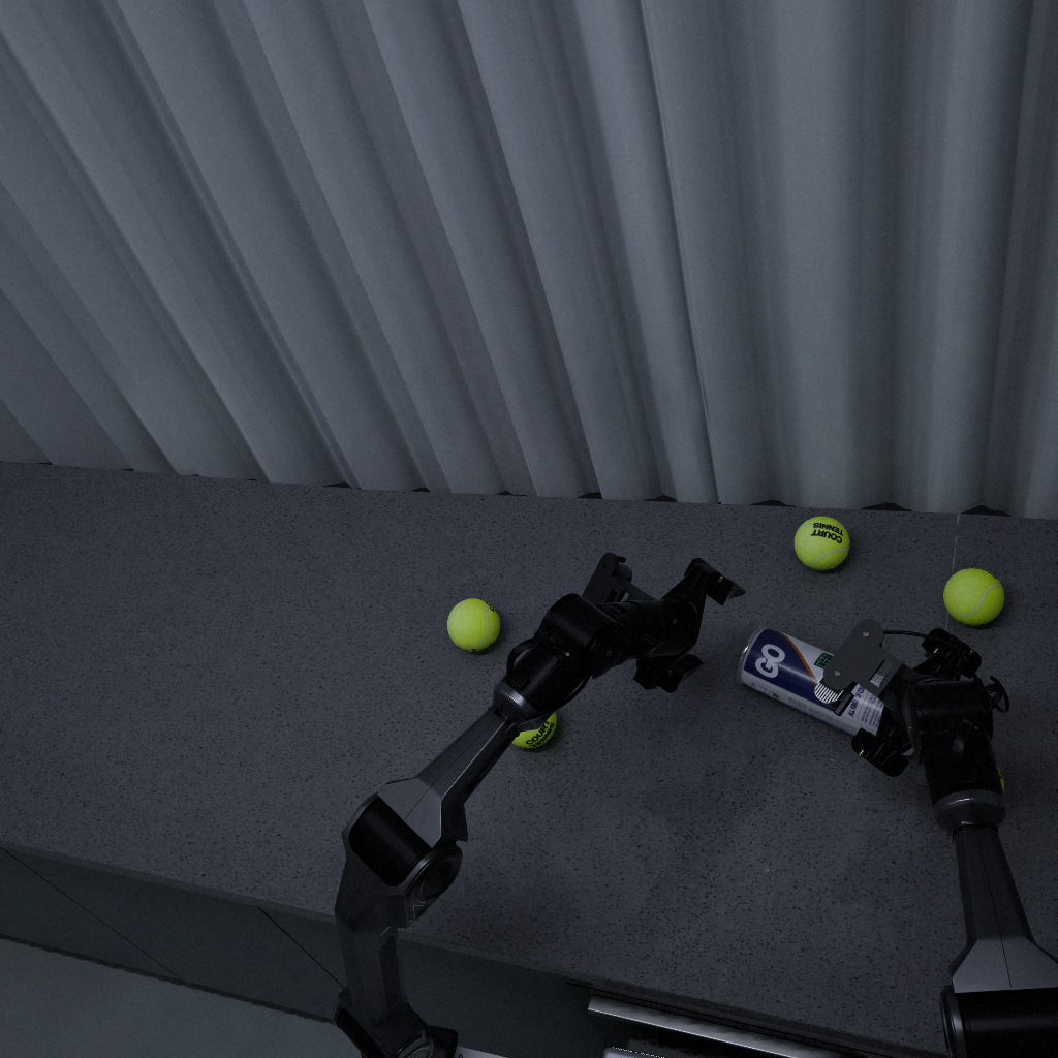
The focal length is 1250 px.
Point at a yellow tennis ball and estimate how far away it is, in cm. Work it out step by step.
Pixel: (478, 626)
Edge pixels: (447, 624), (499, 624)
Size in pixels = 499 - 447 = 52 px
Real size ≈ 6.6 cm
Distance = focal length * real size / size in pixels = 1250 * 6.6 / 52 = 158.7 cm
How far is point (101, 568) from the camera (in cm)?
184.1
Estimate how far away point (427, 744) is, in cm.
154.1
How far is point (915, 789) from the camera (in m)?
1.371
